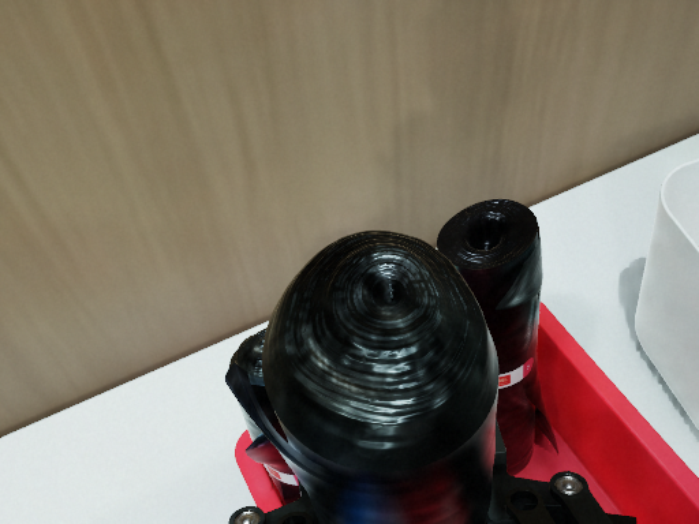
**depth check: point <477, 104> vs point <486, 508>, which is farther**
Point <477, 104>

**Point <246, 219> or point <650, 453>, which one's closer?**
Point <650, 453>

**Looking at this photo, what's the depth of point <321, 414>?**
10.6 cm

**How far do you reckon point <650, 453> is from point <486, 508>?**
22.9 cm

